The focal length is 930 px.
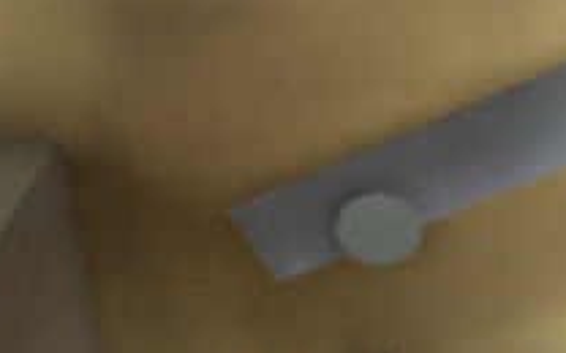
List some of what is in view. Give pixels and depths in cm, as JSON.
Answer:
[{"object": "grey strip", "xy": [444, 175], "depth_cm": 16.6}]

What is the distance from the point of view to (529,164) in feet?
0.535

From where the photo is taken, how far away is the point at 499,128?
160 millimetres

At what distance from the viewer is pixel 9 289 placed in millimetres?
153

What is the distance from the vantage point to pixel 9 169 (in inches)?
6.46

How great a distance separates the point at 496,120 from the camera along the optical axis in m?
0.159

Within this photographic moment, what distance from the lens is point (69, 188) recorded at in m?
0.178

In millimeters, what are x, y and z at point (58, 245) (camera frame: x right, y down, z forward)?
(-39, 12, 174)

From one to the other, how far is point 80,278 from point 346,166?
0.187 feet

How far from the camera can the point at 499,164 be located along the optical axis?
0.537 ft

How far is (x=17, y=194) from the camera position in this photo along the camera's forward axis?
15.7 cm

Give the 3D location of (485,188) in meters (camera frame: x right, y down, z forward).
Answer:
(0.037, 0.002, 0.167)
